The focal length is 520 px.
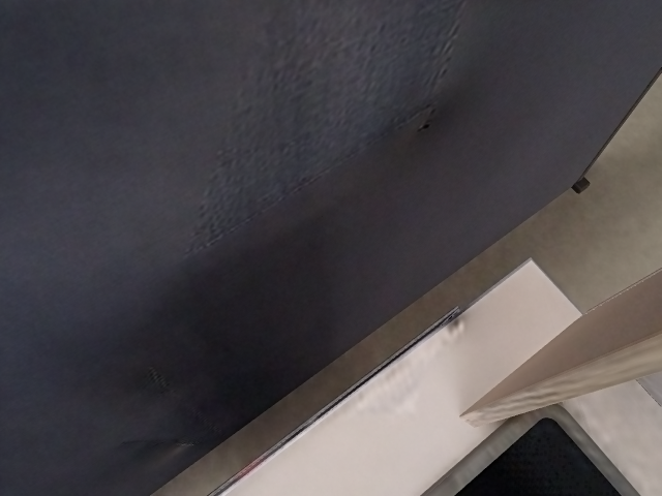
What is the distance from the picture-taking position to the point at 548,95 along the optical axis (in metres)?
0.56

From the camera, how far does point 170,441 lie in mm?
664

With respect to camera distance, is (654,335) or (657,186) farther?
(657,186)

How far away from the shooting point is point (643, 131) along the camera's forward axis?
112.5cm

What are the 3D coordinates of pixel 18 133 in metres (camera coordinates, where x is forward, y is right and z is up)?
(0.211, -0.126, 0.046)

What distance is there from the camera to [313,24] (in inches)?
10.50

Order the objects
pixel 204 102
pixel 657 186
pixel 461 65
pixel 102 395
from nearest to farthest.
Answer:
pixel 204 102
pixel 461 65
pixel 102 395
pixel 657 186

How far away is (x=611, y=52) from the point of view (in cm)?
58.6

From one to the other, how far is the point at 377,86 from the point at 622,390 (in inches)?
8.92

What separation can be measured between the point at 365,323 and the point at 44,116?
2.223 ft

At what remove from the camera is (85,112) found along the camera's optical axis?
8.75 inches

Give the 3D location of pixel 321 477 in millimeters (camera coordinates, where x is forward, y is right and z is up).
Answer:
(216, -4, -95)

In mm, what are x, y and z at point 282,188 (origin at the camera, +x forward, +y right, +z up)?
(369, -34, 42)

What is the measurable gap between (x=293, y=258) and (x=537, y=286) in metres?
0.26

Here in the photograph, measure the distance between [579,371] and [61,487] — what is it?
58.4 centimetres

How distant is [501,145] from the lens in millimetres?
591

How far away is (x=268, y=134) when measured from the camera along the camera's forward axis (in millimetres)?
312

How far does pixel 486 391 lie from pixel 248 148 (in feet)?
0.61

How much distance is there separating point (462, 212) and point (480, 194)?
3.2 cm

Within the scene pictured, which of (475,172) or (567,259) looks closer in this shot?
(475,172)

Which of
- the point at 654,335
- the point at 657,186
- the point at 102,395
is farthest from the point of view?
the point at 657,186

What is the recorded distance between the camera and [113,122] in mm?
235

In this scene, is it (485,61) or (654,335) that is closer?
(654,335)
